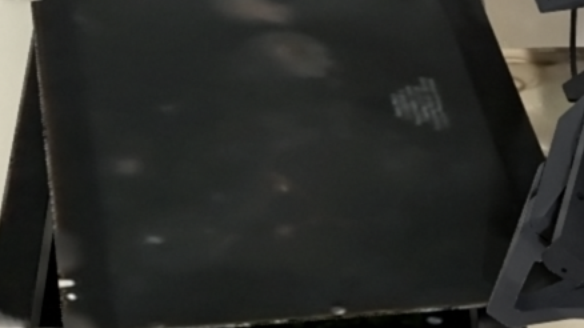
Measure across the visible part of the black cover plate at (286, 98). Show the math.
Actual span ~ 24.3 cm
Opposite edges: (45, 151), (526, 112)
Apparent span = sqrt((526 - 45)**2 + (151 - 112)**2) = 483 px
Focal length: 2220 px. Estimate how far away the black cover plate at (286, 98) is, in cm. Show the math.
Distance from the camera = focal length * actual span / apparent span = 2220 * 24.3 / 483 = 111.7 cm
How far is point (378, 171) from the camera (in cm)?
109.0
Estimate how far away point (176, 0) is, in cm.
120.8
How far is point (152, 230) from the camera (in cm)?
104.2
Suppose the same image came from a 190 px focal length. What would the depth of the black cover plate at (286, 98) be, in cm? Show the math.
Distance from the camera = focal length * actual span / apparent span = 190 * 24.3 / 483 = 9.6 cm
